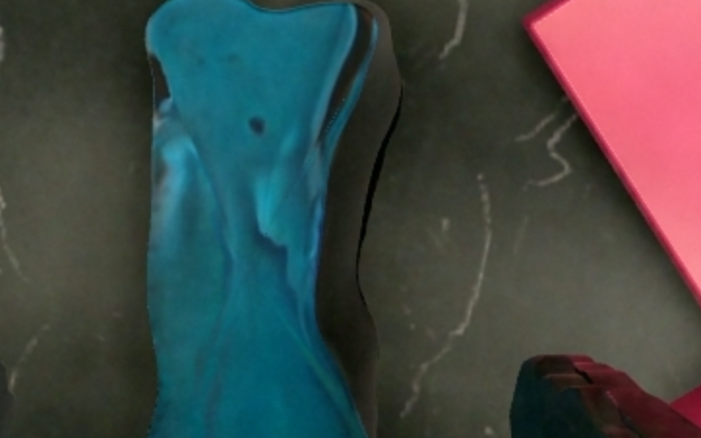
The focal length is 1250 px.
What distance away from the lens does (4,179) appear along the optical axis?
195 mm

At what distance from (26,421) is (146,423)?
2.0 cm

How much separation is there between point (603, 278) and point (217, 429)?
0.215 ft

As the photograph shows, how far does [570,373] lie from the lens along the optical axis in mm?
138

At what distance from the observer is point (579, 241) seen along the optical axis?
199mm

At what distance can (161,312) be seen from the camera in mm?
177

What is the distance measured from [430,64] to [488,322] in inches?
1.67

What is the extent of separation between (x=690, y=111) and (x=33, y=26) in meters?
0.100

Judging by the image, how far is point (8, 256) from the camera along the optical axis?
0.198 metres

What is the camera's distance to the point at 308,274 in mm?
177

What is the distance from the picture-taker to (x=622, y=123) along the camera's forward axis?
186 mm

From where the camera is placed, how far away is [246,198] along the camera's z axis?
17.5 cm

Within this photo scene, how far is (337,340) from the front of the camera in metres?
0.185

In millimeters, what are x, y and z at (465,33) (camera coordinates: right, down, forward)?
(18, -28, 191)

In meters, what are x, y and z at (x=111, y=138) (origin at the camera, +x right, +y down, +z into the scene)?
(-0.037, -0.013, 0.194)

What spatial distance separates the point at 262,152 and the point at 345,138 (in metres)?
0.012

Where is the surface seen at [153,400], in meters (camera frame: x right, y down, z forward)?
(-0.032, 0.030, 0.204)
